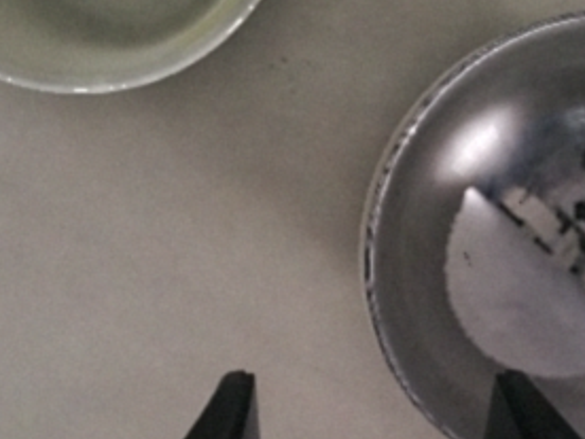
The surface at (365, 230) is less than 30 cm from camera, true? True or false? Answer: True.
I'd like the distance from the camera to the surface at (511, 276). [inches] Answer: About 8.7 in.
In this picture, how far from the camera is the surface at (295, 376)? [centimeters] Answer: About 23.7 cm.
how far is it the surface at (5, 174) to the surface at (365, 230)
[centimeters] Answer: About 14.7 cm.
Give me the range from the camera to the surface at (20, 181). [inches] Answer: About 9.1 in.
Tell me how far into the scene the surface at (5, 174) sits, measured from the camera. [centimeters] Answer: About 23.1 cm.
